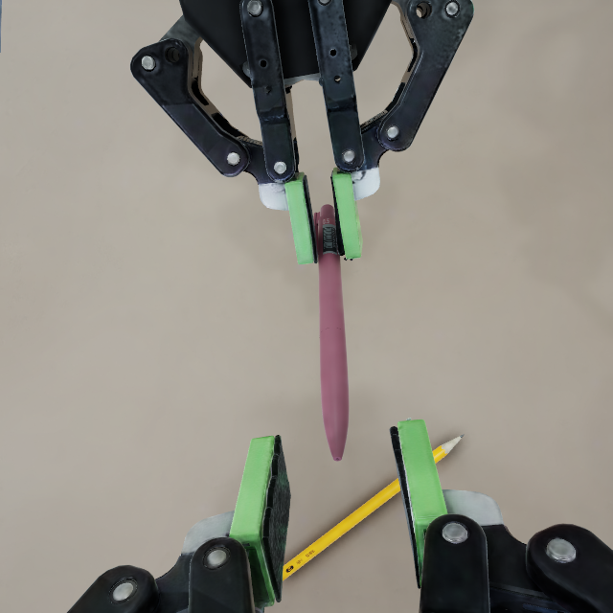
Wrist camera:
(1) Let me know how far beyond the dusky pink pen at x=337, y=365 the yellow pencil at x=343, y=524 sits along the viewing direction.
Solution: roughly 0.179 meters
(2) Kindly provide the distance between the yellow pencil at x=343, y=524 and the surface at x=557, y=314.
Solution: roughly 0.210 meters
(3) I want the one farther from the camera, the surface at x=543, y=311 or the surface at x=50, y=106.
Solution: the surface at x=50, y=106
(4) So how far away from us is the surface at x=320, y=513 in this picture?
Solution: roughly 0.381 meters
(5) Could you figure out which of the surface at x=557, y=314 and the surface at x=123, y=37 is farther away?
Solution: the surface at x=123, y=37
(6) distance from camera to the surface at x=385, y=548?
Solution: roughly 0.371 meters
